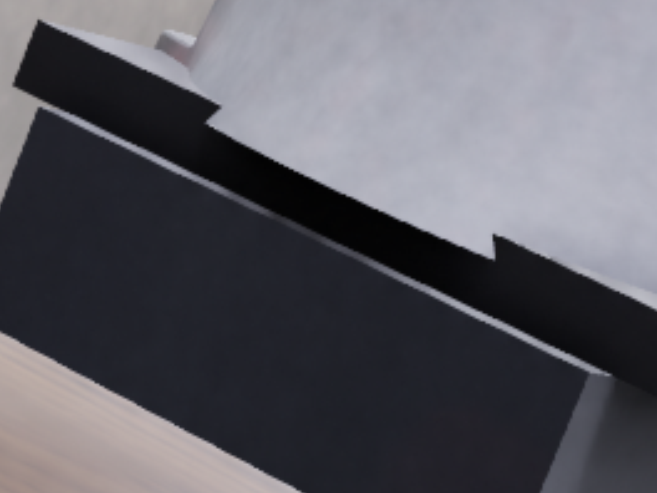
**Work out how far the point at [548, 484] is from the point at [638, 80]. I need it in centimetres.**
About 8.3cm.

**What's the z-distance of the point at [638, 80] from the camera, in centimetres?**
About 79.5cm.

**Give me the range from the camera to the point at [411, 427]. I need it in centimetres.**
About 78.3cm.

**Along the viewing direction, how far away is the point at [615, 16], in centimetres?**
About 79.4cm.

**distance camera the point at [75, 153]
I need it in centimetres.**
About 83.0cm.

